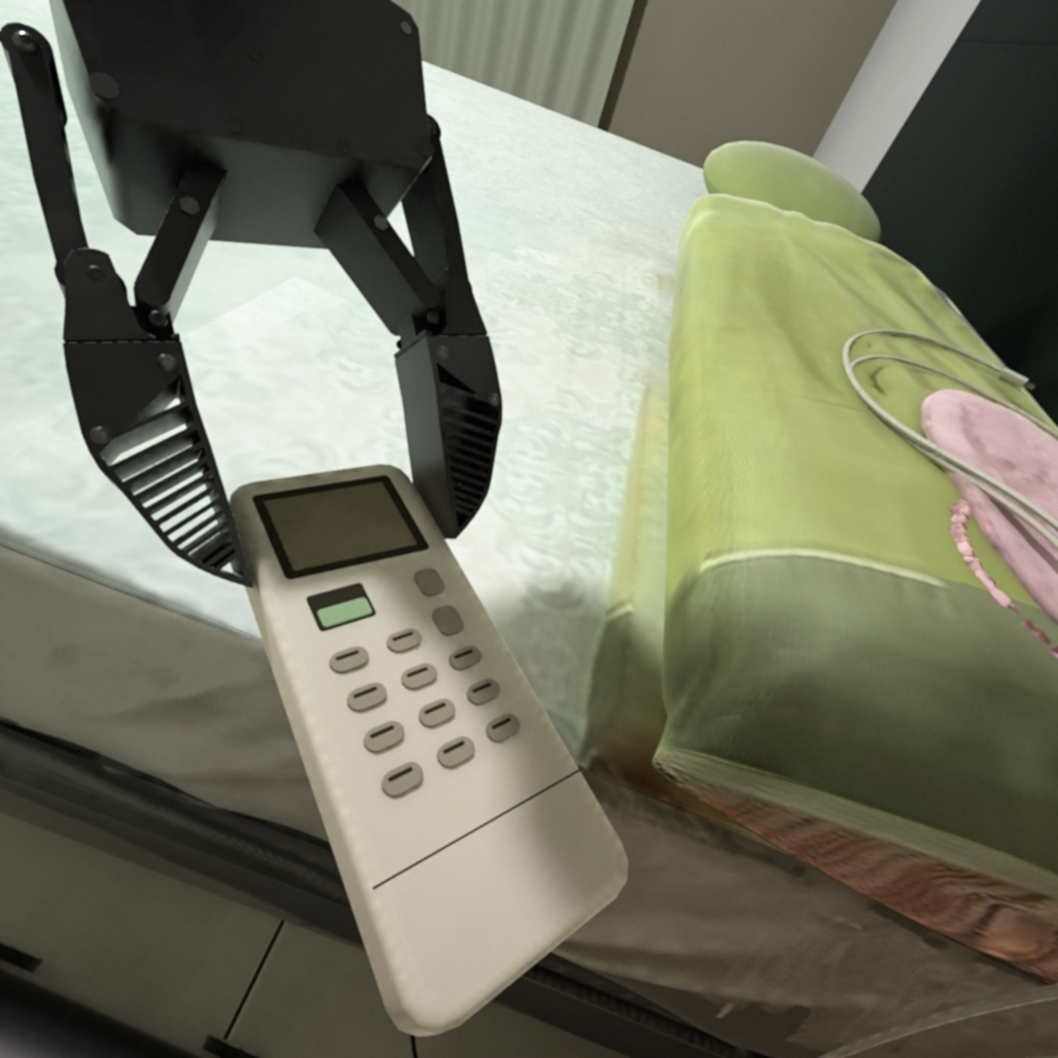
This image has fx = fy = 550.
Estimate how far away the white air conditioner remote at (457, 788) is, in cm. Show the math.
Actual size ≈ 13.7 cm
Opposite edges: (350, 467), (520, 976)
Size in the image = √((520 - 350)² + (976 - 467)²) = 537 px
Distance = focal length · actual size / size in the image = 550 · 13.7 / 537 = 14.0 cm
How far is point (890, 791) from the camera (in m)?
0.185
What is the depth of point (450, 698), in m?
0.137
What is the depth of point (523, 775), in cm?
13.1
